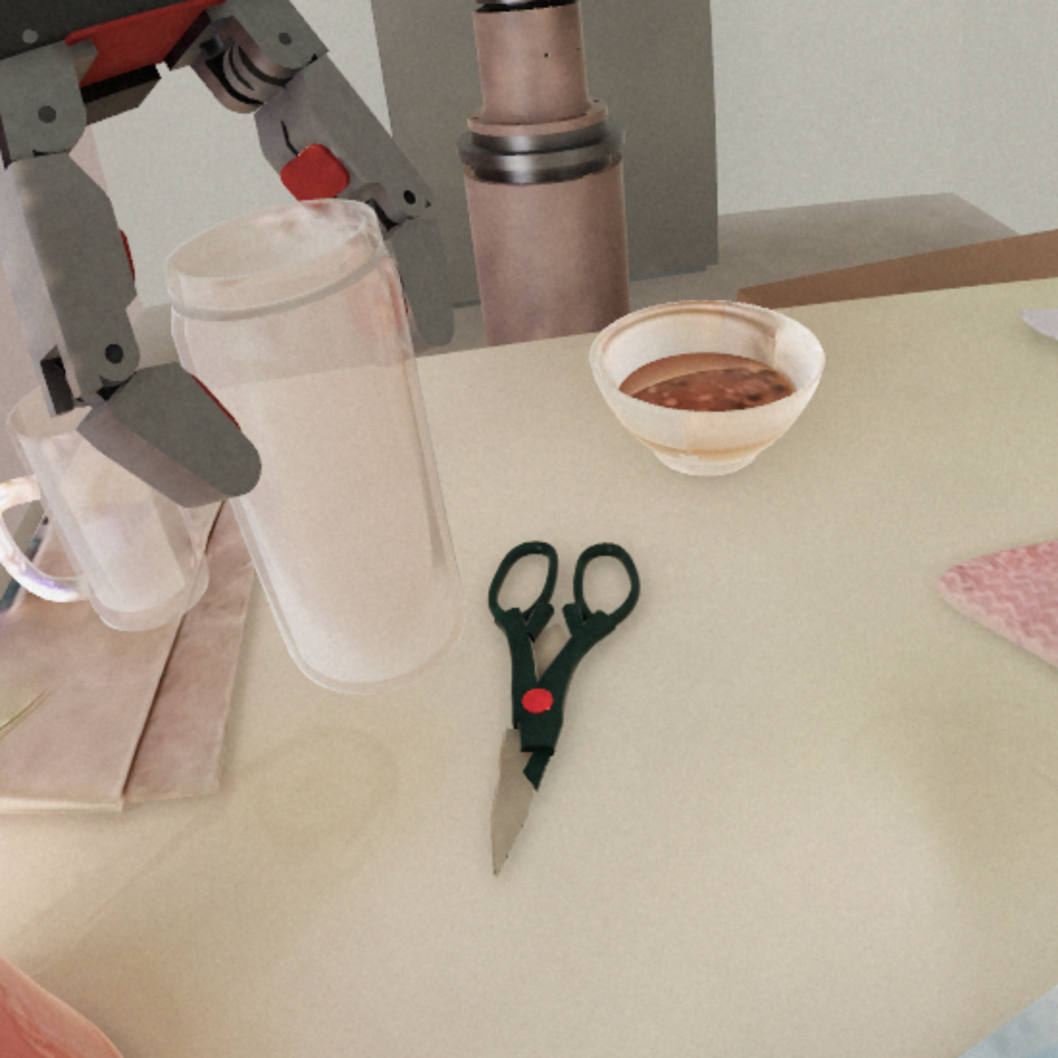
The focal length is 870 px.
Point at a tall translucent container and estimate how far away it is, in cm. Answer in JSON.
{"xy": [302, 358], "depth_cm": 25.2}
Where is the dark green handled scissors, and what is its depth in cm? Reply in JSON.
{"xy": [531, 689], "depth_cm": 40.3}
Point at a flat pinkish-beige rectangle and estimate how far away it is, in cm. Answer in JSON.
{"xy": [77, 726], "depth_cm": 40.1}
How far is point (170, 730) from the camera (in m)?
0.41
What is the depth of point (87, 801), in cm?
36.0
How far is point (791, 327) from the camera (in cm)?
55.5
